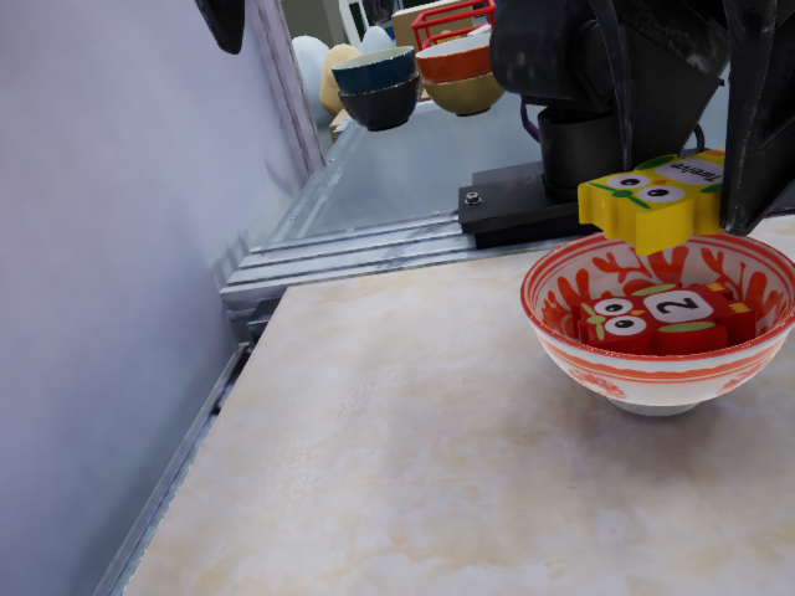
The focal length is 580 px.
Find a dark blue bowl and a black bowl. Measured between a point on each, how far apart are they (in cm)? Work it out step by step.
Dark blue bowl: at (390, 72), depth ≈ 77.4 cm
Black bowl: at (375, 106), depth ≈ 79.3 cm
Gap in the image plane ≈ 4.4 cm
Depth gap = 79.3 − 77.4 = 1.9 cm
Total distance = √(gap in the image plane² + depth gap²) = √(4.4² + 1.9²) = 4.8 cm
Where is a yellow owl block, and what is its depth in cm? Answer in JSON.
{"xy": [620, 204], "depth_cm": 24.2}
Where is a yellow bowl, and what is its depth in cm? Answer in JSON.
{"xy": [450, 98], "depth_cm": 76.1}
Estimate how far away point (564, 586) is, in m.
0.213
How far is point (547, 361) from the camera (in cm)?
32.6
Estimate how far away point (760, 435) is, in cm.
25.2
